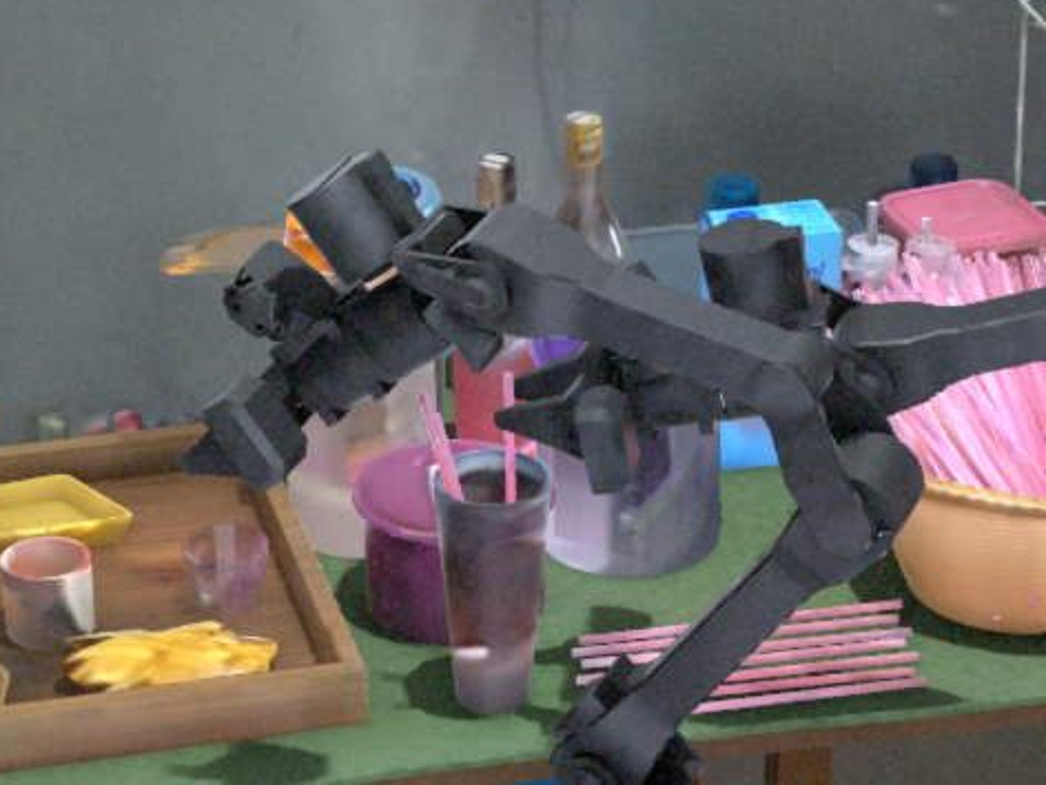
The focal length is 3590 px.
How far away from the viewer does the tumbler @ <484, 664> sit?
2.48 m
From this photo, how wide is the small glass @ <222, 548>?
0.06 m
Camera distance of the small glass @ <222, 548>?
2.64 m
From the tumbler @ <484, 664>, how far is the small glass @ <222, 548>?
0.26 m
